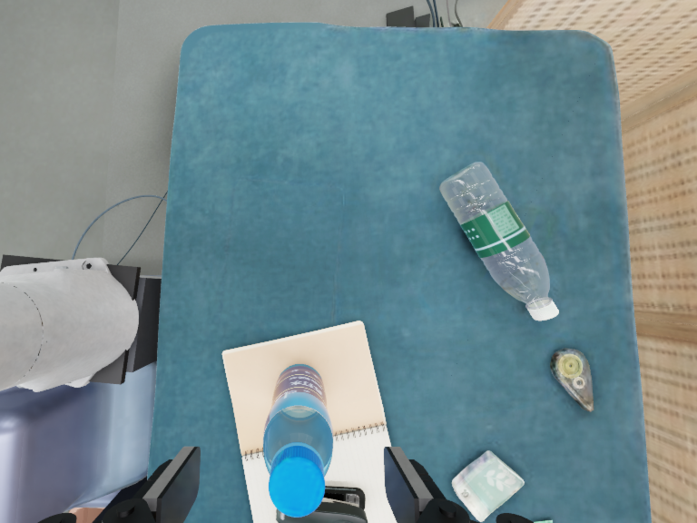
The straight-line distance between the blue capped bottle @ x=301, y=409 and point x=288, y=344 is 6.1 in.
Depth comparison of the blue capped bottle @ x=301, y=409 and point x=288, y=344: the farther is point x=288, y=344.
The distance from the camera to point x=166, y=275 comes out to 15.3 in.
